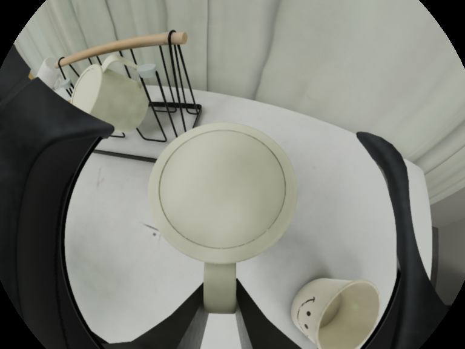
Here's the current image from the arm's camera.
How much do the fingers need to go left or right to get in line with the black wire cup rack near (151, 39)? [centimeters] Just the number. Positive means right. -8.0
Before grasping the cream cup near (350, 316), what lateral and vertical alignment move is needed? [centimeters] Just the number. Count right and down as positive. [+16.8, +13.5]
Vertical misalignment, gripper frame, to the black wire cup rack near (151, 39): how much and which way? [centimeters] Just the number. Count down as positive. -20.2
